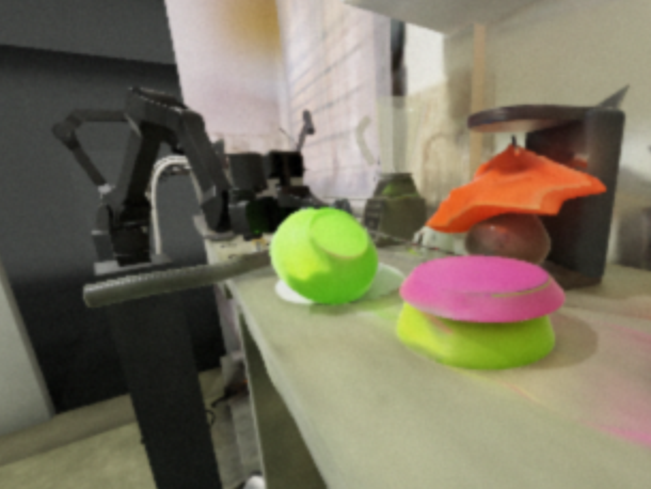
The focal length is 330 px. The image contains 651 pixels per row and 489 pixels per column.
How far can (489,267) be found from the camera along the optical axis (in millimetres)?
350

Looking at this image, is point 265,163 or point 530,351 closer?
point 530,351

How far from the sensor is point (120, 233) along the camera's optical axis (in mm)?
856

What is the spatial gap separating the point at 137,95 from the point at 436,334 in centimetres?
66.5

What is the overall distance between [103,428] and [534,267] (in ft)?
7.086

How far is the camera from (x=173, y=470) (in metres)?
0.927

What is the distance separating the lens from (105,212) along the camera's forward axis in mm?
827

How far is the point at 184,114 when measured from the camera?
65.7 centimetres

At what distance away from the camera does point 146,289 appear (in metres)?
0.605

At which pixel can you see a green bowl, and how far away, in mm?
[344, 248], 448 mm

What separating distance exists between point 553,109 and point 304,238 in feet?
1.202

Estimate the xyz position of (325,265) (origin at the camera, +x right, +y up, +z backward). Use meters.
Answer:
(0.008, -0.029, -0.431)

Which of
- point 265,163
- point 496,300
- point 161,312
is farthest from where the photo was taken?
point 161,312

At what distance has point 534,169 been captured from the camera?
0.418m

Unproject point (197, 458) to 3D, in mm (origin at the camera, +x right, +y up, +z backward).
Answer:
(-327, -586, -953)

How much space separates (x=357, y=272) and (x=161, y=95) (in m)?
0.526

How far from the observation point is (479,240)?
459 mm

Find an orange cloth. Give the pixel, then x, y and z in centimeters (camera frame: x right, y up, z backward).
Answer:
(536, 193), at (27.8, 6.7, -38.2)

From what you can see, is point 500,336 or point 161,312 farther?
point 161,312

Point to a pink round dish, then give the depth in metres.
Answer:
[477, 285], 0.300 metres
